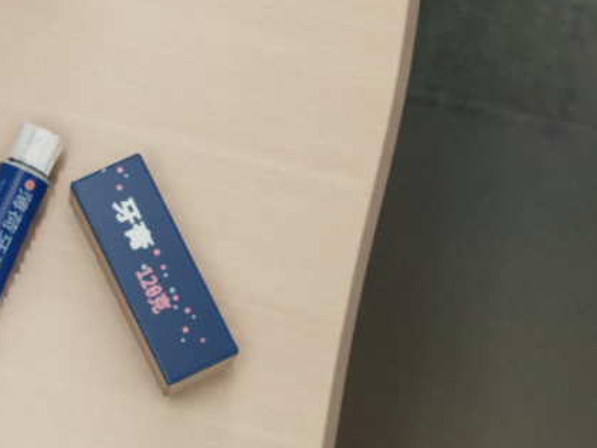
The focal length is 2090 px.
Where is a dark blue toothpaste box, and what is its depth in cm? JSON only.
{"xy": [126, 206], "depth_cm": 131.3}
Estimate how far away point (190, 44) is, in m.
1.40
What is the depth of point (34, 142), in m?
1.33
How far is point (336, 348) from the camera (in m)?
1.34
